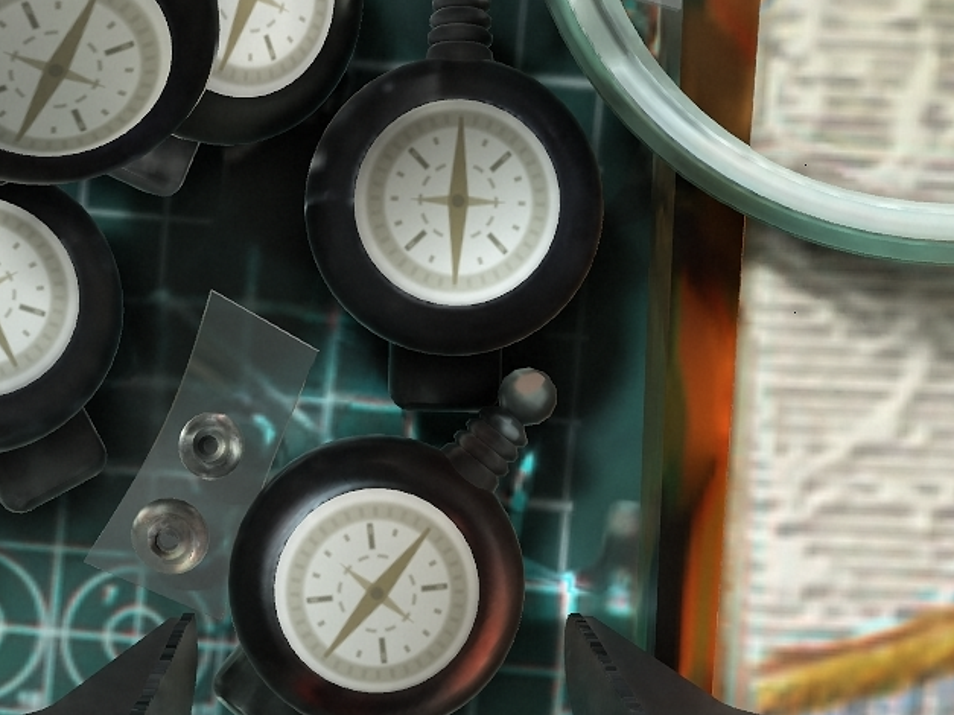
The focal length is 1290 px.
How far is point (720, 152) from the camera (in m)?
0.125
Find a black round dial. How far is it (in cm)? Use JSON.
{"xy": [320, 616], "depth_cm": 13.6}
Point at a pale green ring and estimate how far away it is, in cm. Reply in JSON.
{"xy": [851, 213], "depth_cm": 12.2}
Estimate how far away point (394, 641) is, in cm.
13.6
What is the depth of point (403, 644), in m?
0.136
